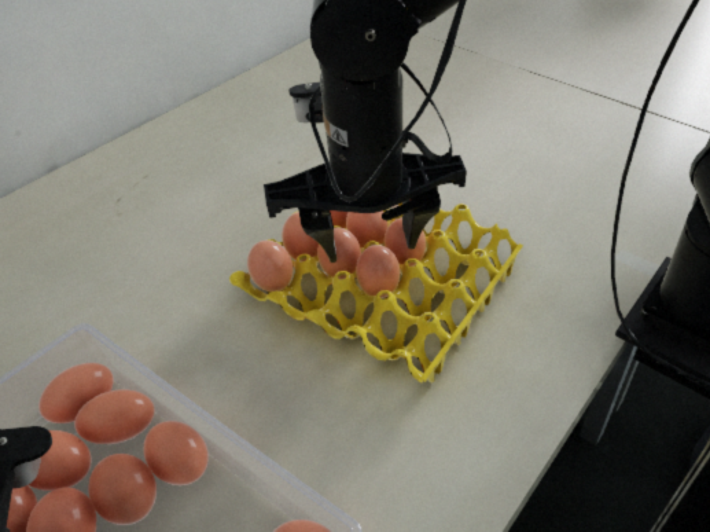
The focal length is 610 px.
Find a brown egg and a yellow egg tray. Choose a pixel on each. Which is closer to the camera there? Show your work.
Brown egg: pixel (114, 476), depth ~ 43.9 cm
Yellow egg tray: pixel (442, 282), depth ~ 63.2 cm
Compare the depths: 43.9 < 63.2
Answer: brown egg
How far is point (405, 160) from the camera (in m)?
0.515
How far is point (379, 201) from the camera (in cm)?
47.8
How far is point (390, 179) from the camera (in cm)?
46.7
